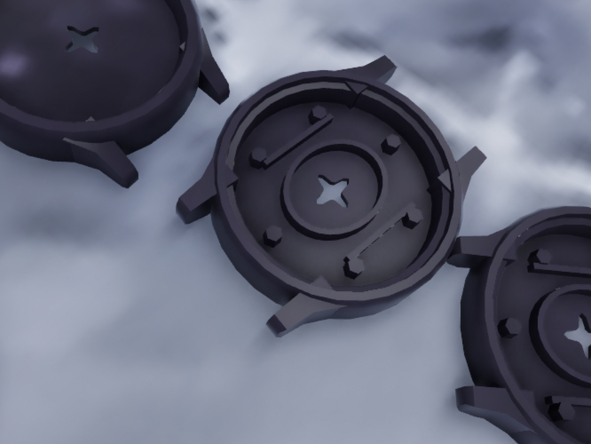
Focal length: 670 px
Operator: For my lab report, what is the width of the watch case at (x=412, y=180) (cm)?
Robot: approximately 4.9 cm
